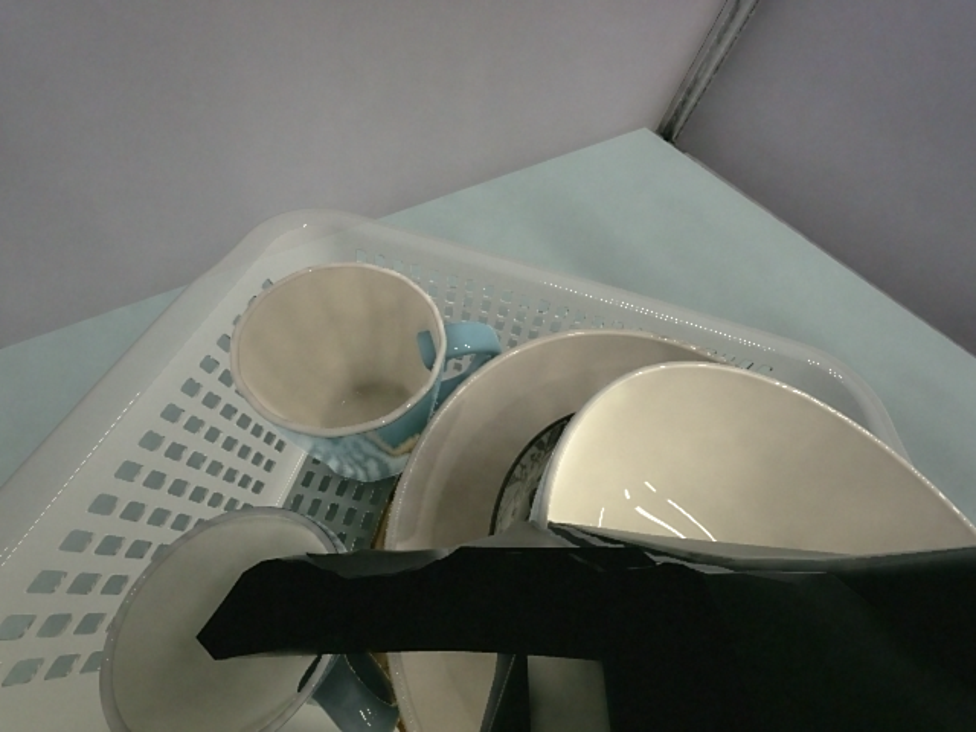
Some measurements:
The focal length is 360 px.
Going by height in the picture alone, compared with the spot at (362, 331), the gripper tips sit lower.
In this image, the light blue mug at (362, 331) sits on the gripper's left.
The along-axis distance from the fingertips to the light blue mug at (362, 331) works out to 13.5 cm.
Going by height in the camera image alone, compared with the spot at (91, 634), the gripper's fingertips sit higher.
